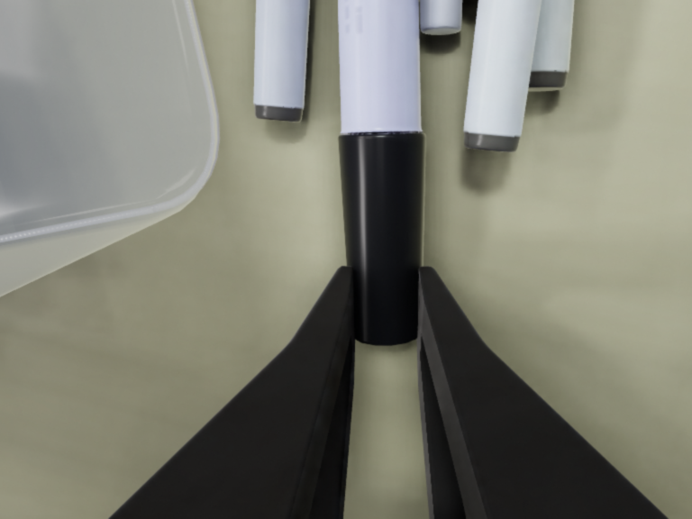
Operator: Depth estimate for the point at [86, 418], please. (in centimeters) Tell me briefly.
Robot: Roughly 16 cm from the viewpoint.
Operator: In this image, which is closer: the point at [377, 331] or the white pen at [509, 40]? Tell me briefly.
Robot: The closer one is the white pen at [509, 40].
Operator: Using depth, how far is the point at [646, 50] from the white pen at [509, 40]? (in centimeters) Tell me briefly.
Robot: Just about 3 cm.
Operator: Looking at this photo, what's the depth of the point at [296, 333]? (in centimeters) Tell me briefly.
Robot: Looks like 9 cm.
